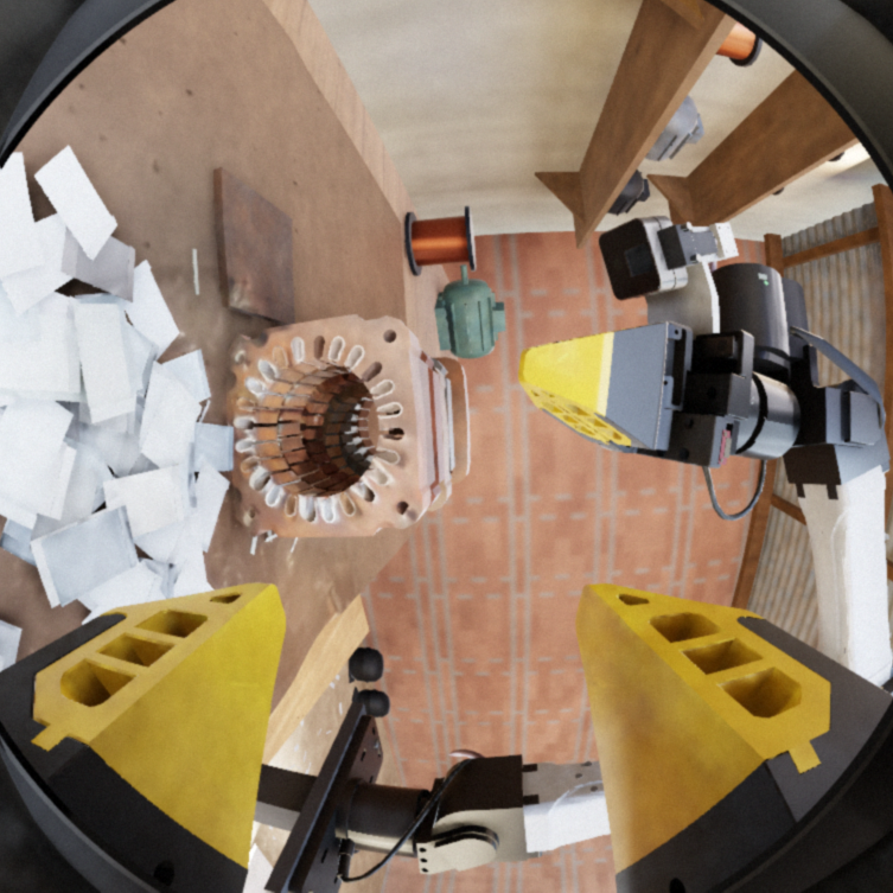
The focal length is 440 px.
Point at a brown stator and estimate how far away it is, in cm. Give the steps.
Position in the image: (274, 498)
Edges: (318, 320), (335, 537)
Span in pixels = √((335 − 318)² + (537 − 320)²) = 218 px
Physical span ≈ 11.6 cm
Depth = focal length × physical span / span in pixels = 440 × 11.6 / 218 = 23.4 cm
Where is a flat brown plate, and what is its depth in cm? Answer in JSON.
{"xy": [244, 215], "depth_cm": 23.2}
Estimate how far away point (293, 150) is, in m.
0.300
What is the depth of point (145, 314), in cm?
16.4
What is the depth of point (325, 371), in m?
0.263
